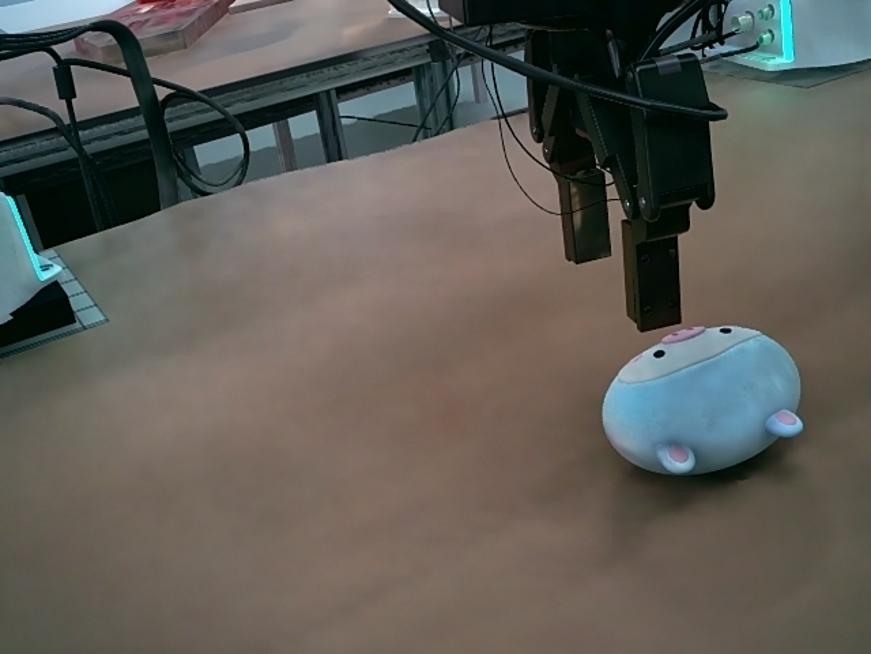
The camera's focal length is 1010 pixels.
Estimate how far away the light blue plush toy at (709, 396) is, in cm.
53.0
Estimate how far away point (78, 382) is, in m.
0.751
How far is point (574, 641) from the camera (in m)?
0.449
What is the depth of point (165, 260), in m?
0.955
